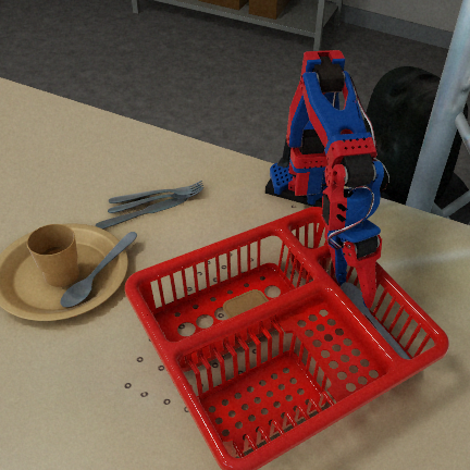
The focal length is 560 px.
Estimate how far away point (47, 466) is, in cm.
56.0
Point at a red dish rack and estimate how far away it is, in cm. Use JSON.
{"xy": [177, 356], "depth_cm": 58.9}
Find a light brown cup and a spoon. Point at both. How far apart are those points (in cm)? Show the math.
Light brown cup: at (57, 250), depth: about 72.3 cm
Spoon: at (77, 289), depth: about 71.0 cm
Difference across the image: about 5.9 cm
Depth difference = 72.3 - 71.0 = 1.3 cm
Total distance = sqrt(difference across the image^2 + depth difference^2) = sqrt(5.9^2 + 1.3^2) = 6.0 cm
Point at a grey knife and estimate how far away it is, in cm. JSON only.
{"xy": [167, 203], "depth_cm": 84.8}
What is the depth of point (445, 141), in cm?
95.4
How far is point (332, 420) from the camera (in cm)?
55.6
